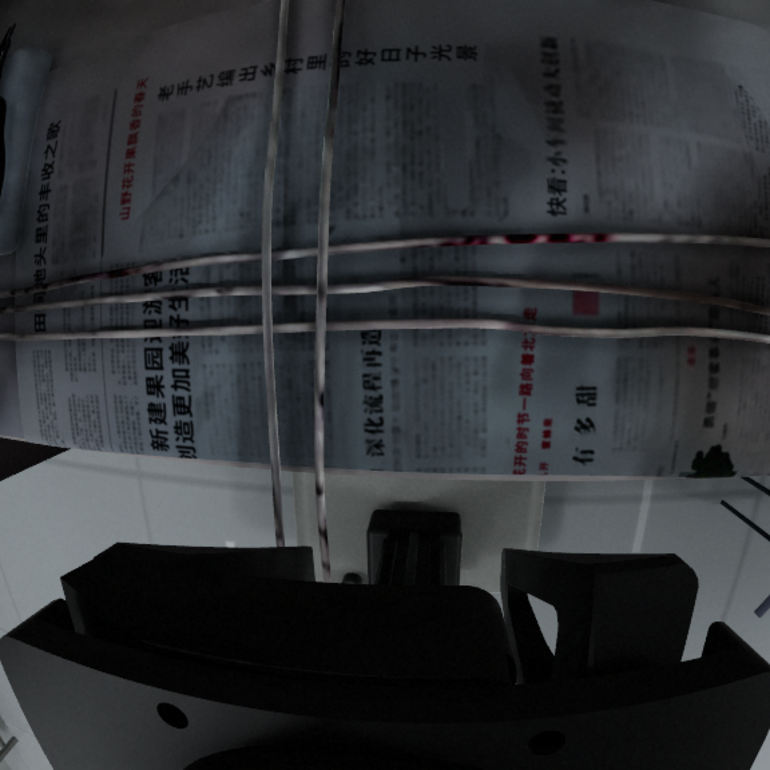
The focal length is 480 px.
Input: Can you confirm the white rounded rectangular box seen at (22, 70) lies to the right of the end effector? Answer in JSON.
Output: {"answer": false}
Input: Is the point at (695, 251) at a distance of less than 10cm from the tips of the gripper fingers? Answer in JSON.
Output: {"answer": false}
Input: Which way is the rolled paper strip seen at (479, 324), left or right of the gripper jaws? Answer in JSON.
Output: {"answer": "right"}
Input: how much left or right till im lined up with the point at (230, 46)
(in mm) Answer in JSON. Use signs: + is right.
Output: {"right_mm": -108}
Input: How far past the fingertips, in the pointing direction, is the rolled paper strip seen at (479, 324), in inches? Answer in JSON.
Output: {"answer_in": 3.5}
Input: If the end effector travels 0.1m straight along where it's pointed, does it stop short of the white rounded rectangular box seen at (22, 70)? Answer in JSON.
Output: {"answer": false}
